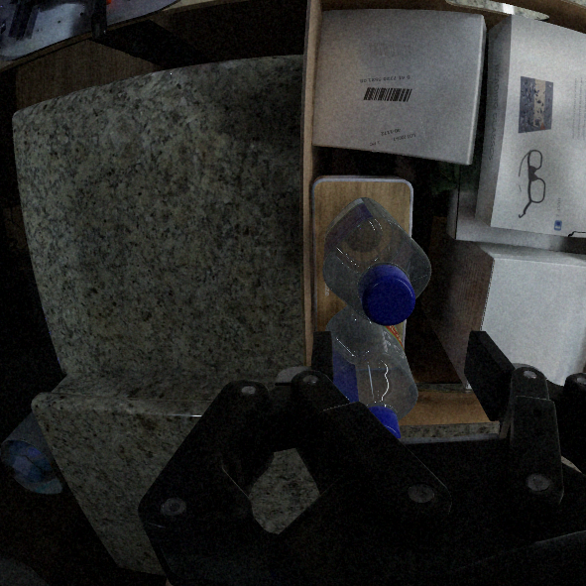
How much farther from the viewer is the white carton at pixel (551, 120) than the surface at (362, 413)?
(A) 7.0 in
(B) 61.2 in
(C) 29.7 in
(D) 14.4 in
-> (A)
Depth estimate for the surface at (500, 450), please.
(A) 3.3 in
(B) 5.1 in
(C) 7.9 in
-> (A)
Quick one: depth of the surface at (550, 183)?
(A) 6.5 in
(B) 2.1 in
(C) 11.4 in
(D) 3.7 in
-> (C)
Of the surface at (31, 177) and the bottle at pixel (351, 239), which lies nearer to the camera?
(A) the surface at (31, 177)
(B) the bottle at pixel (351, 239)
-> (B)
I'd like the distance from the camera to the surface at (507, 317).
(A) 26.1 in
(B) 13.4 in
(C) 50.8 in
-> (B)
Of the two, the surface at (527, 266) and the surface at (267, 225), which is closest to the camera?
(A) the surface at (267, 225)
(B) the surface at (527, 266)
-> (B)
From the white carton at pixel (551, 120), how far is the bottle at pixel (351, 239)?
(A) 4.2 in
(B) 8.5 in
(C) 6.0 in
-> (B)
